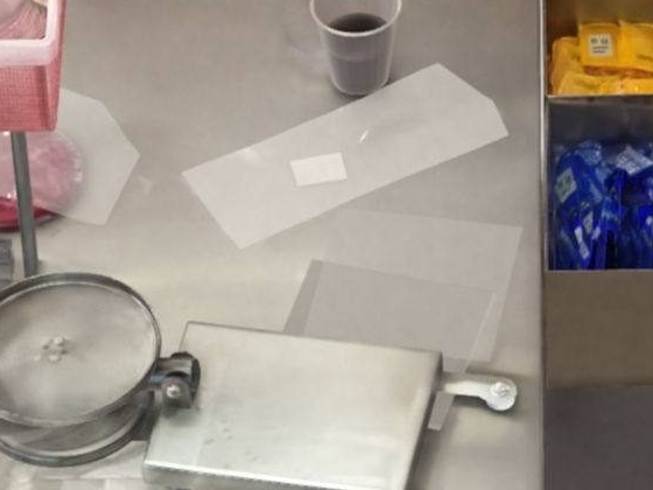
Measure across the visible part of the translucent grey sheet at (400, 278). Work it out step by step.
True span ≈ 15.0 cm
Edge pixels: (321, 266), (505, 295)
Span in the image = √((505 − 321)² + (295 − 266)²) = 186 px
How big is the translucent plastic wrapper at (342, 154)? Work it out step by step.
True span ≈ 25.5 cm
Edge pixels: (210, 211), (483, 94)
Span in the image = √((483 − 210)² + (211 − 94)²) = 297 px
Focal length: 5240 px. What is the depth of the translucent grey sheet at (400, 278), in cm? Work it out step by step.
Distance = focal length × true span ÷ span in the image = 5240 × 15.0 ÷ 186 = 422.6 cm
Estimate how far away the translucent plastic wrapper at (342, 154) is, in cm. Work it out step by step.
Distance = focal length × true span ÷ span in the image = 5240 × 25.5 ÷ 297 = 449.9 cm
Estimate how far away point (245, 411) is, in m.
4.025
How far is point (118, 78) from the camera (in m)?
4.354
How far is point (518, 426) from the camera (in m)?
4.043
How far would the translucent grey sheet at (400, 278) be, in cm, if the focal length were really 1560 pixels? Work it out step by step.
Distance = focal length × true span ÷ span in the image = 1560 × 15.0 ÷ 186 = 125.8 cm
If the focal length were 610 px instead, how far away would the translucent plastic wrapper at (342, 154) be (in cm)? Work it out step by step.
Distance = focal length × true span ÷ span in the image = 610 × 25.5 ÷ 297 = 52.4 cm
